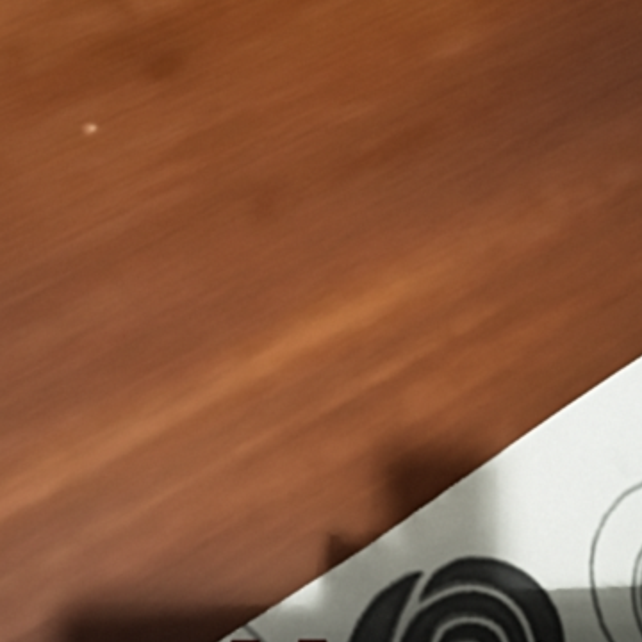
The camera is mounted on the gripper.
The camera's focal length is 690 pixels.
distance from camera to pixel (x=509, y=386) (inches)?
Somewhere near 7.2 inches.
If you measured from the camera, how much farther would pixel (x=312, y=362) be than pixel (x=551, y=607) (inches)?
Pixel (x=312, y=362) is farther by 1.1 inches.
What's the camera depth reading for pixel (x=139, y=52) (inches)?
I'd say 9.2 inches.
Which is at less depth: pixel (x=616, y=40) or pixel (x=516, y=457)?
Pixel (x=516, y=457) is the nearer one.
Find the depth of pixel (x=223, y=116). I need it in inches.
8.7 inches, roughly.
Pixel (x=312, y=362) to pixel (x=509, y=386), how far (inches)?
The distance is about 2.1 inches.
